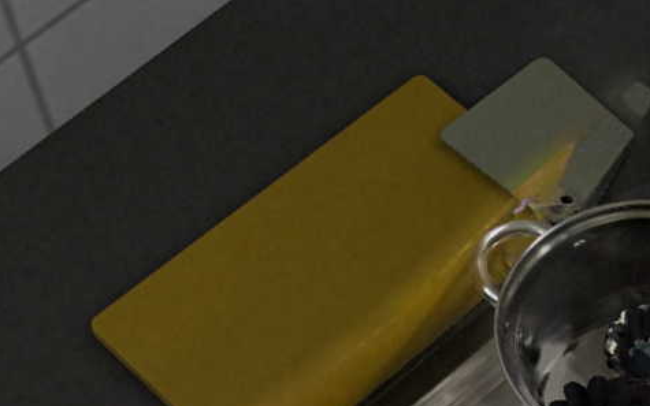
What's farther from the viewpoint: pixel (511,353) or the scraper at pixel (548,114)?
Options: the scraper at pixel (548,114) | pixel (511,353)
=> the scraper at pixel (548,114)
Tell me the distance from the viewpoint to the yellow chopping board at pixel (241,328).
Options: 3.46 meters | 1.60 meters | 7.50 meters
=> 1.60 meters
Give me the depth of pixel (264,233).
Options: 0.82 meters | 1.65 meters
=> 1.65 meters
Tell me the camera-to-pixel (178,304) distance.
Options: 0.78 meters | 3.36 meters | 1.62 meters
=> 1.62 meters
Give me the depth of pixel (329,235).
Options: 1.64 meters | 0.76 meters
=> 1.64 meters
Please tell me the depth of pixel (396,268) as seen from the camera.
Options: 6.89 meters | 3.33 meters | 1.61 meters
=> 1.61 meters
